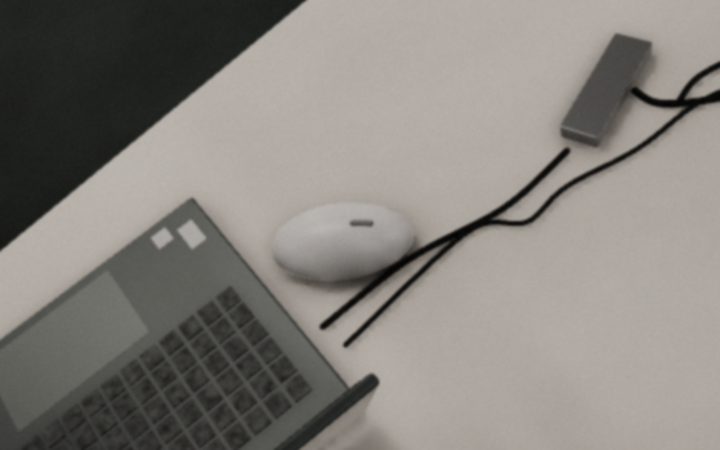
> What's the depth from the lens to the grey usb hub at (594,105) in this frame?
68.9cm
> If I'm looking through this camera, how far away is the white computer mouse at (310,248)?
66.0cm
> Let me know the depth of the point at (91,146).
188.6cm
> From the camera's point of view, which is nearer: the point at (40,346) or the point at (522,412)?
the point at (522,412)
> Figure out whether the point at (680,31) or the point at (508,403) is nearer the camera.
the point at (508,403)
